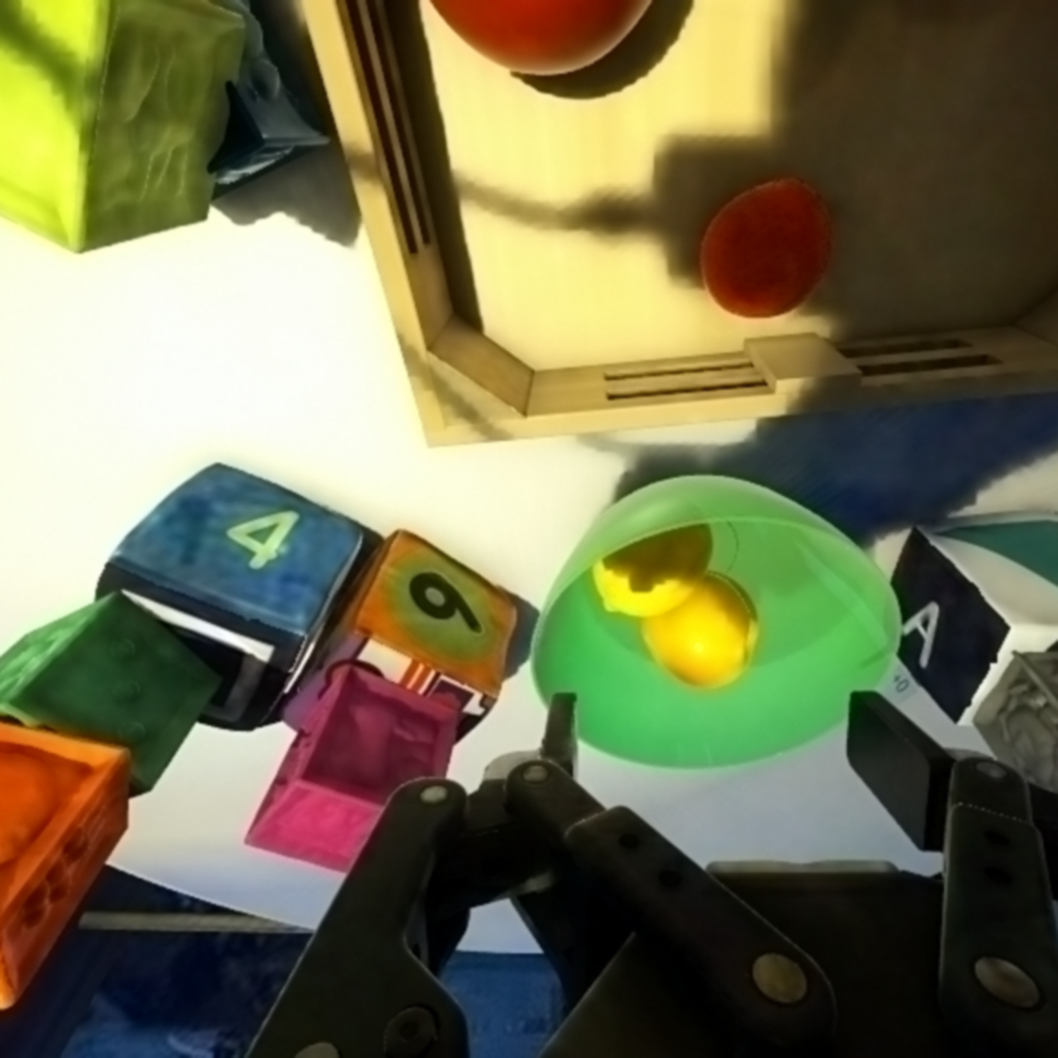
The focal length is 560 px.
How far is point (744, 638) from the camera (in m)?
0.27
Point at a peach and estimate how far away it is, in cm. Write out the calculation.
Pixel: (720, 630)
Edge pixels: (663, 667), (752, 602)
Size in the image = √((752 - 663)² + (667 - 602)²) = 110 px
Actual size ≈ 5.5 cm
Distance = focal length · actual size / size in the image = 560 · 5.5 / 110 = 28.0 cm
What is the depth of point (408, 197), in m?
0.18
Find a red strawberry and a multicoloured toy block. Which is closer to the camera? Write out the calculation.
Red strawberry: pixel (785, 243), depth ≈ 17.9 cm
Multicoloured toy block: pixel (412, 645), depth ≈ 24.4 cm
Depths: 17.9 < 24.4
Answer: red strawberry
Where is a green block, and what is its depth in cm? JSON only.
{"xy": [83, 691], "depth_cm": 19.2}
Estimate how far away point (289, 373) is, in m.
0.24
